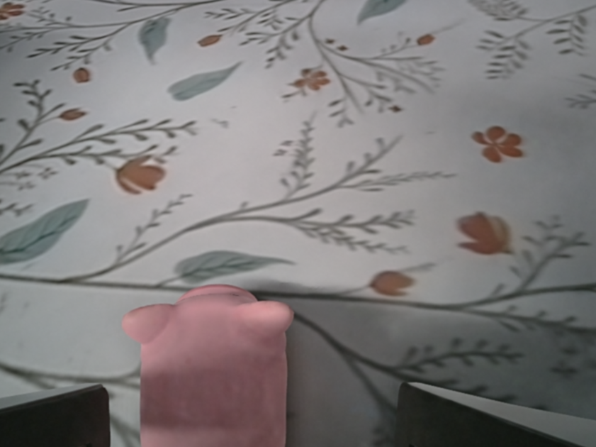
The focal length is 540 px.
Is the gripper going to be short of point (118, 51) even after moving 20 centimetres in the direction it points?

No

How much up-down offset separates point (460, 155) from the TCP's approach line in the tool frame? In centimetres, please. No need to be exact.

Up 5 centimetres

How far apart are the jaw tips and point (227, 96)? In centimetres, please. No need to be exact.

Around 13 centimetres

The gripper must shift which way to line up with point (460, 155), left or right?

Right

